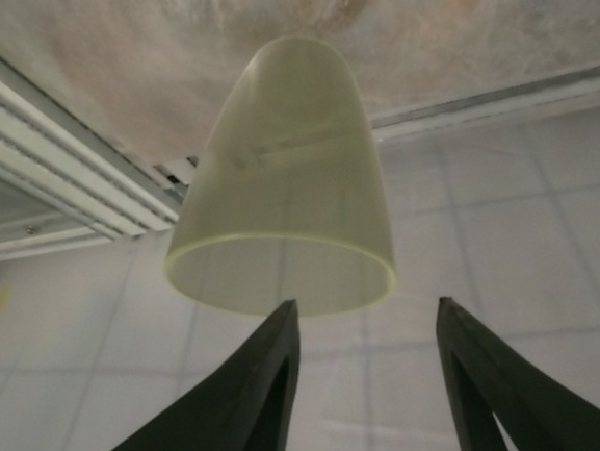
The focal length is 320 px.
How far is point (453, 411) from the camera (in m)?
0.080
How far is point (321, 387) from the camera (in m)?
0.193
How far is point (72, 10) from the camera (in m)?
0.138
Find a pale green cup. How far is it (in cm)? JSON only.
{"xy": [314, 161], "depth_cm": 9.1}
